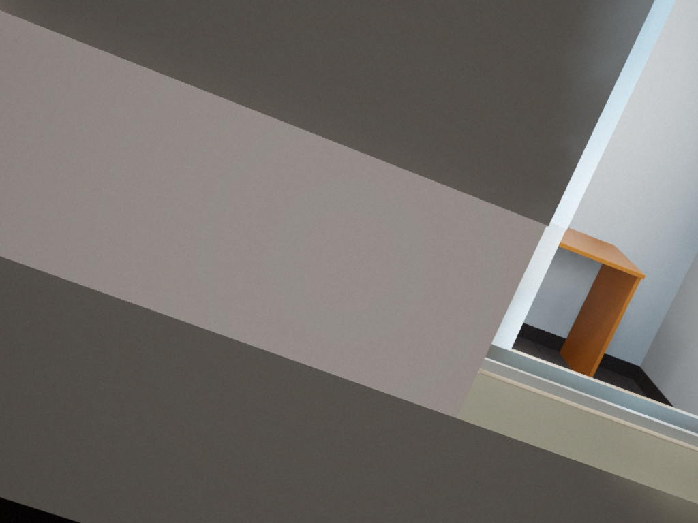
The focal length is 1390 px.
What's the range from the camera to the surface at <617, 99>, in metres? Reply in plain English.
=> The camera sees the surface at <617, 99> at a depth of 4.04 metres.
For this image, determine the depth of the surface at <579, 187>. Report lengths in metres. Reply in plain English.
=> The surface at <579, 187> appears at a camera distance of 4.10 metres.
Camera-to-surface at <649, 33> range, in metres? Reply in plain English.
=> From where the picture was taken, the surface at <649, 33> is about 3.99 metres away.
I'd like the distance from the camera to the surface at <605, 127>. Report lengths in metres. Reply in plain English.
=> From the viewpoint of this photo, the surface at <605, 127> is 4.06 metres away.
